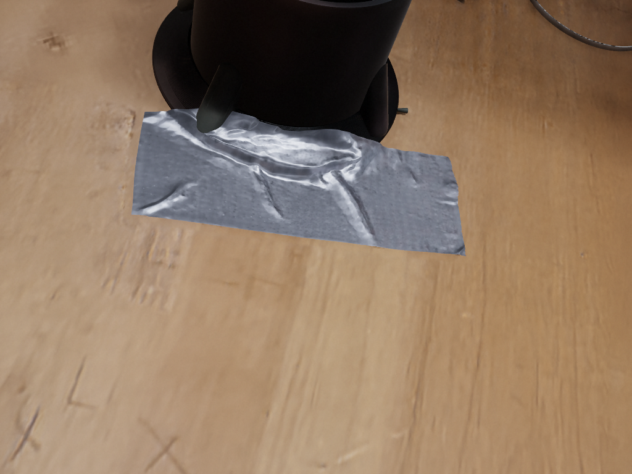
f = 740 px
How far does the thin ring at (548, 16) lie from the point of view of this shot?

0.377 m

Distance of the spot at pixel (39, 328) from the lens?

0.225 m

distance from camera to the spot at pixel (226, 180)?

0.272 m

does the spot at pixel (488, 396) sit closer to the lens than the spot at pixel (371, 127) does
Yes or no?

Yes

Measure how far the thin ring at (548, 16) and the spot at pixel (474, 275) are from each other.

0.172 m

